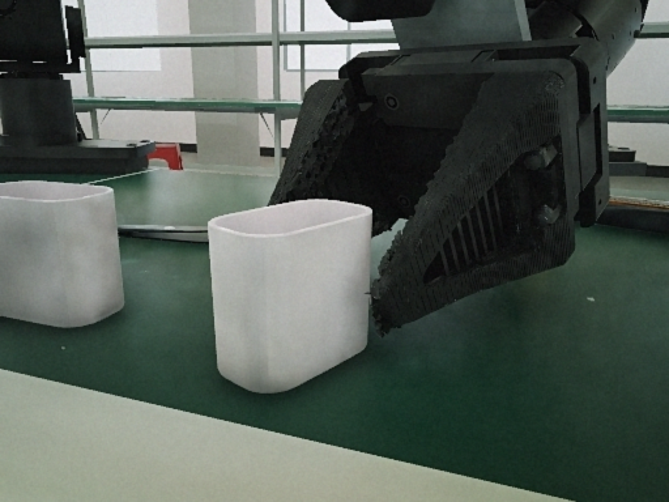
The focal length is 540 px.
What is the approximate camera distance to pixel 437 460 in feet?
0.38

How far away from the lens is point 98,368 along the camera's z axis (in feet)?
0.51

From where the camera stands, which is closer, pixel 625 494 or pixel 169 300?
pixel 625 494

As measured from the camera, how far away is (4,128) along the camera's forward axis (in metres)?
0.49

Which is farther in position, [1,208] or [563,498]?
[1,208]

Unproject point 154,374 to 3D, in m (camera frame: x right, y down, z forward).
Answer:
(-0.050, 0.034, 0.151)

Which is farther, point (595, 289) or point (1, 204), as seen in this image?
point (595, 289)

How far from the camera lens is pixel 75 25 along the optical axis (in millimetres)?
475

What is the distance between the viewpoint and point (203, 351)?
6.50 inches

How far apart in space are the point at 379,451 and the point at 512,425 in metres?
0.03

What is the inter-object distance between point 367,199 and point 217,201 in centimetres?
18.7

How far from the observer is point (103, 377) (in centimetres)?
15.0

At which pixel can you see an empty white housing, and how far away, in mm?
(275, 264), 131 mm

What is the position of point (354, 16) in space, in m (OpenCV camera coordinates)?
(0.007, -0.081, 0.188)

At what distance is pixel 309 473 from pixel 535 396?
0.07 m

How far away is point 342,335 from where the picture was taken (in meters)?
0.15

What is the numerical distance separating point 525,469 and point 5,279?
0.549 ft

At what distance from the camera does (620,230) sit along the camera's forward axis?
0.31 m
